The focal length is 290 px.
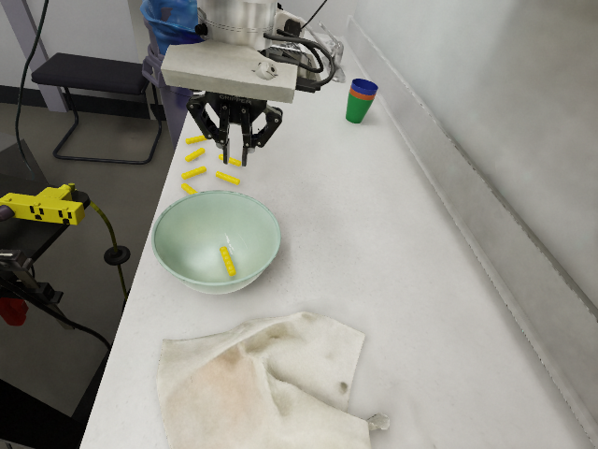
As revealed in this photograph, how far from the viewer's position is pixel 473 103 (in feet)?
2.131

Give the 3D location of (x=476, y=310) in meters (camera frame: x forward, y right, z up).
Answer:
(0.494, 0.299, -0.143)

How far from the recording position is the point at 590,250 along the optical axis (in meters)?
0.420

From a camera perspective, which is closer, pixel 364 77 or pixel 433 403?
pixel 433 403

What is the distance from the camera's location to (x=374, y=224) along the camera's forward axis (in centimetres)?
59.4

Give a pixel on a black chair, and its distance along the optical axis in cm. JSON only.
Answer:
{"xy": [85, 71], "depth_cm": 166.6}

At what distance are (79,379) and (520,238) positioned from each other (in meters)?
1.387

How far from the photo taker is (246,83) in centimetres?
29.5

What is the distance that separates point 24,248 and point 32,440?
0.533 m

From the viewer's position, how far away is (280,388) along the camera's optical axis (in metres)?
0.334

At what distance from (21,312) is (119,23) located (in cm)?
197.1

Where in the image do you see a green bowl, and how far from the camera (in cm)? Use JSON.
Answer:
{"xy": [194, 217], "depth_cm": 45.1}

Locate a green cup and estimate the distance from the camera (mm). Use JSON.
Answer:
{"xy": [367, 86], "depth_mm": 857}

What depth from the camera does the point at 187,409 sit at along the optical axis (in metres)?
0.324

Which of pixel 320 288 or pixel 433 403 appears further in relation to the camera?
pixel 320 288

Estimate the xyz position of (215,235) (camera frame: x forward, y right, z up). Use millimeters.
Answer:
(476, -135, -17)

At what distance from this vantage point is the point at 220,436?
1.031 ft

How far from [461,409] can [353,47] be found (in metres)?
1.439

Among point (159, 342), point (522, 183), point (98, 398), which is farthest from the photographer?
point (522, 183)

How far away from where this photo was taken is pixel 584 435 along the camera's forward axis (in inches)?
15.23
